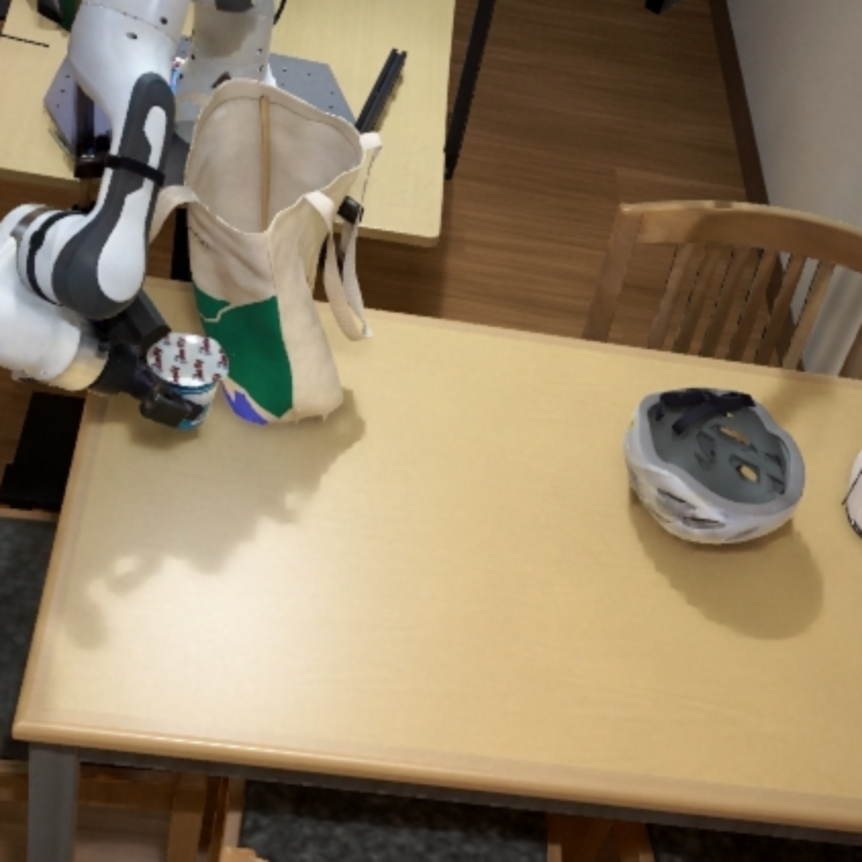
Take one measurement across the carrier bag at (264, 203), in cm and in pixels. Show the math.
Physical span ~ 43.0 cm
Opposite edges: (255, 422), (270, 85)
Span in the image = sqrt((270 - 255)**2 + (422 - 85)**2) = 337 px
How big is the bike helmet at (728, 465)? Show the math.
Physical span ~ 22.3 cm
Opposite edges: (627, 465), (804, 465)
Span in the image = 804 - 627 = 177 px
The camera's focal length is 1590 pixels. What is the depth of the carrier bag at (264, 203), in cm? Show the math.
Depth = focal length * physical span / span in the image = 1590 * 43.0 / 337 = 202.9 cm
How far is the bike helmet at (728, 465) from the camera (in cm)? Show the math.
Depth = focal length * physical span / span in the image = 1590 * 22.3 / 177 = 200.3 cm
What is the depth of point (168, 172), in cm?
226.5
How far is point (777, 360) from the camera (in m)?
3.571
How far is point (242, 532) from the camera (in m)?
1.931
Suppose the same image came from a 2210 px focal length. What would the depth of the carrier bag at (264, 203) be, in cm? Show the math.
Depth = focal length * physical span / span in the image = 2210 * 43.0 / 337 = 282.0 cm
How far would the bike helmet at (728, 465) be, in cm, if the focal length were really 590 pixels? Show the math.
Depth = focal length * physical span / span in the image = 590 * 22.3 / 177 = 74.3 cm
